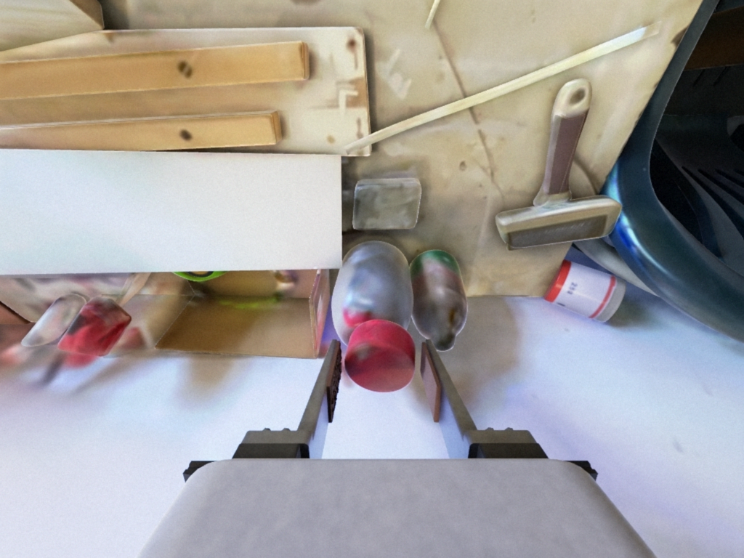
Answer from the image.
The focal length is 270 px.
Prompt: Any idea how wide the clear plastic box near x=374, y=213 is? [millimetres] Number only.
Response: 59

